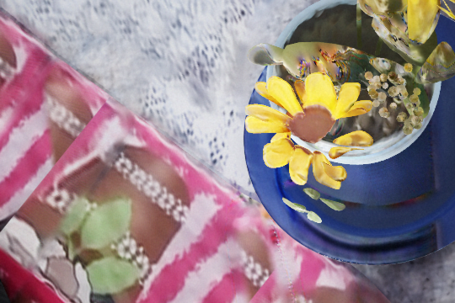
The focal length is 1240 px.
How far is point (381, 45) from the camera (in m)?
0.846
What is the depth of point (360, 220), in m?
0.919
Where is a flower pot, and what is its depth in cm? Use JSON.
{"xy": [361, 50], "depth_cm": 82.3}
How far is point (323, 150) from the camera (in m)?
0.867
